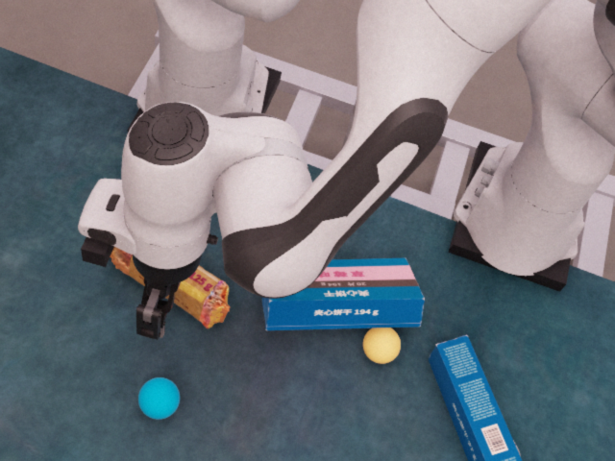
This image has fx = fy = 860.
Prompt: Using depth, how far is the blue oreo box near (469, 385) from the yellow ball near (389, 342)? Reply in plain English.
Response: I get 114 millimeters.

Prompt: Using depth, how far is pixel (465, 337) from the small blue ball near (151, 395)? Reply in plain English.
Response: I get 409 millimeters.

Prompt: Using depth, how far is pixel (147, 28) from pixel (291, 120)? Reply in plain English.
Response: I get 588 millimeters.

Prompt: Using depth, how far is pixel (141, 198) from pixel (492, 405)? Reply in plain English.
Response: I get 545 millimeters.

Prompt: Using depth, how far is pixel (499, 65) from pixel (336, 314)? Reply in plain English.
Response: I get 1582 millimeters.

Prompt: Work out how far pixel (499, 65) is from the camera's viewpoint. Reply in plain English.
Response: Roughly 2473 millimeters from the viewpoint.

